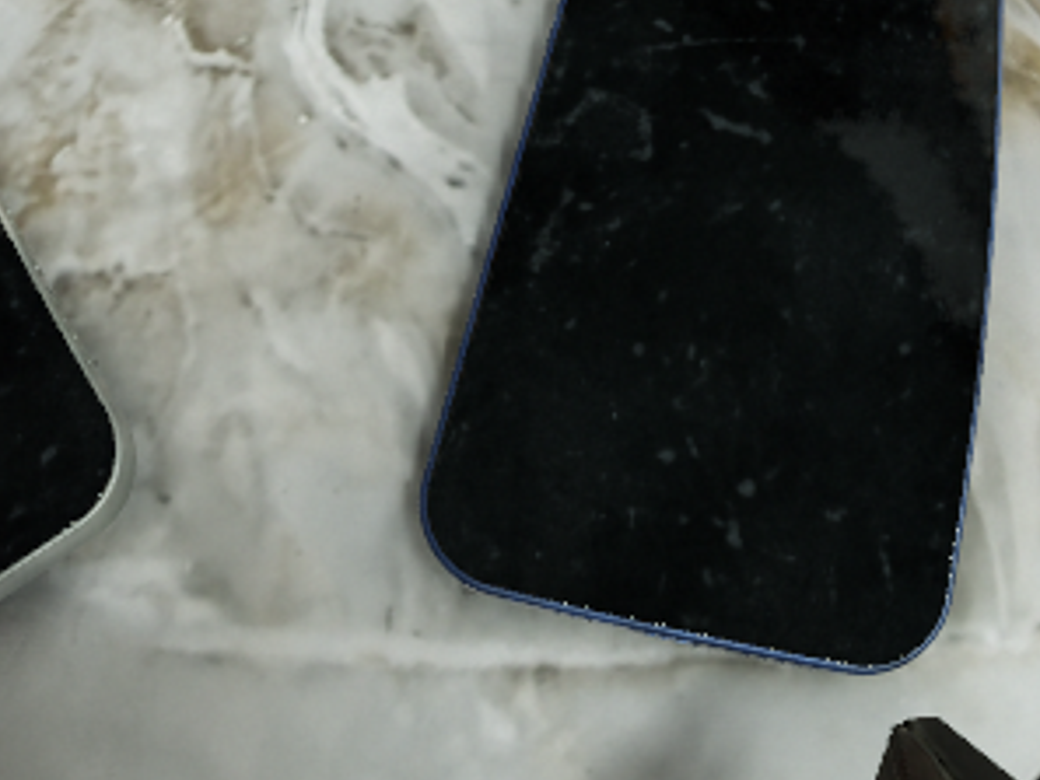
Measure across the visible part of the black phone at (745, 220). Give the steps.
Real size ≈ 7.1 cm
Opposite edges: (511, 165), (990, 278)
Apparent size = √((990 − 511)² + (278 − 165)²) = 492 px
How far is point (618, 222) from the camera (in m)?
0.151
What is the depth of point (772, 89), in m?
0.160
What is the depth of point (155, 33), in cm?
17.3
